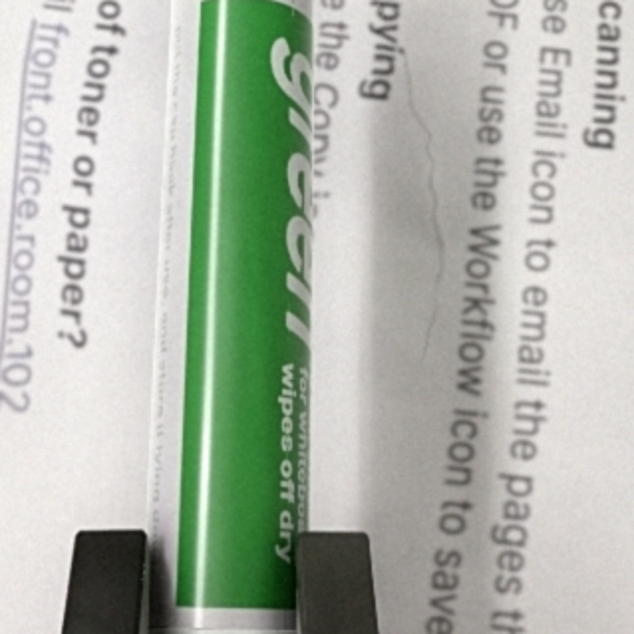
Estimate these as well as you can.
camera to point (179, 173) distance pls 126 millimeters
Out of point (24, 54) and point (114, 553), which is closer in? Point (114, 553)
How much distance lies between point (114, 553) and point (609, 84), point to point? 118 millimeters
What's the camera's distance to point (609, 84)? 189 millimeters
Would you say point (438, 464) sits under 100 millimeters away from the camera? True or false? False
